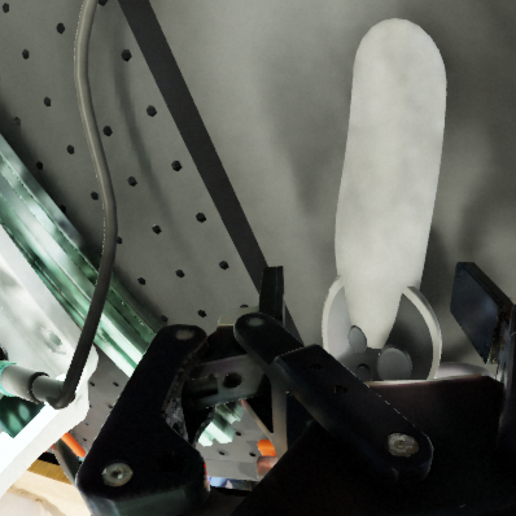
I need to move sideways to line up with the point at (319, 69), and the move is 2 cm to the left.
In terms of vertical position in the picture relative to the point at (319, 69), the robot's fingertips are further down.
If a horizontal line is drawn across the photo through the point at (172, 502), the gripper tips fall above it.
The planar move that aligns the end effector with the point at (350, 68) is 1 cm to the left and 8 cm up.
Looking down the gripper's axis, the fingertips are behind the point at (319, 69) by 2 cm.
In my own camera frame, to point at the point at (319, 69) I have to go up.
